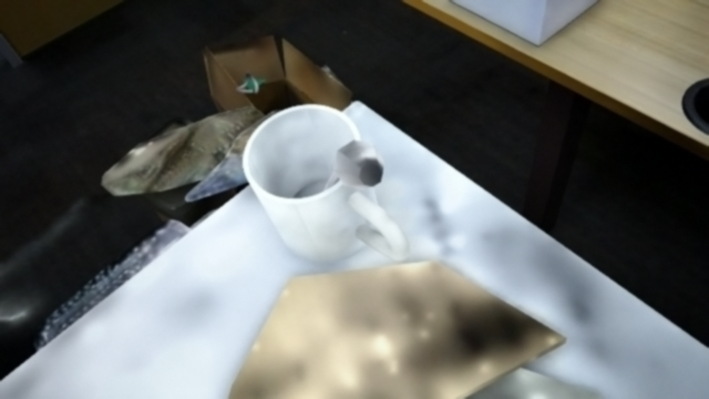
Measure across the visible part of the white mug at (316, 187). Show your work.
Real size ≈ 10.0 cm
Endpoints: (282, 110), (349, 258)
Size in pixels = √((349 - 282)² + (258 - 110)²) = 162 px
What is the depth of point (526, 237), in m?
0.345
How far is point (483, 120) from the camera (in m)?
1.734
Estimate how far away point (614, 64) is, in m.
0.606
